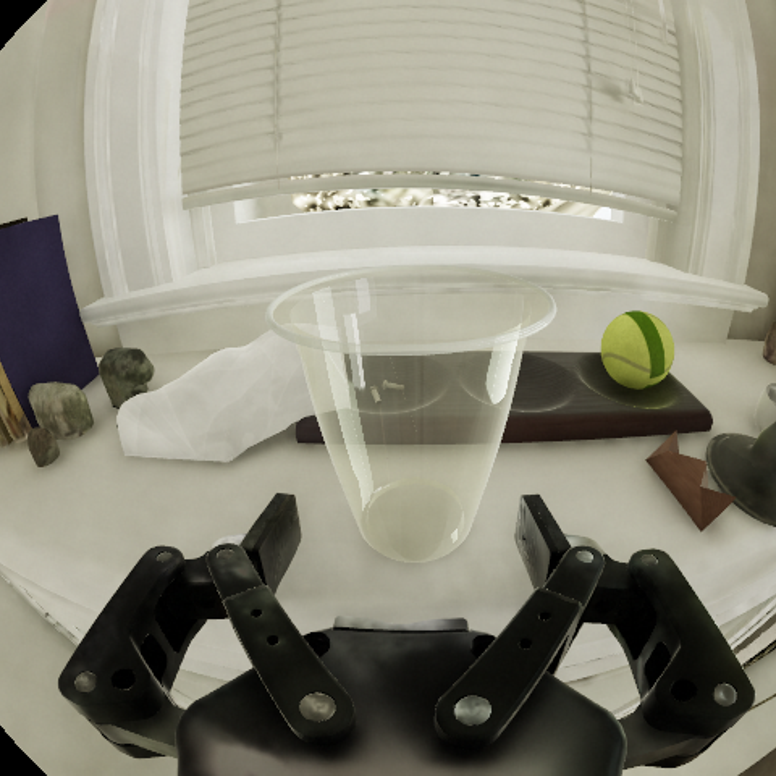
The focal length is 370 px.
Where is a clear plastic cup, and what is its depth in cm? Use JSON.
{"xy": [443, 442], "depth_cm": 10.6}
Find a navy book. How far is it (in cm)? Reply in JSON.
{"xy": [12, 298], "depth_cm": 18.8}
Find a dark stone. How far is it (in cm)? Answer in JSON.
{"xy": [113, 371], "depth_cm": 24.8}
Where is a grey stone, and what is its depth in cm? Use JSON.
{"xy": [63, 422], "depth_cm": 21.1}
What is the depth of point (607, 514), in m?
0.169
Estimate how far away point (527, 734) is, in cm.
4.1
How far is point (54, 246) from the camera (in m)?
0.237
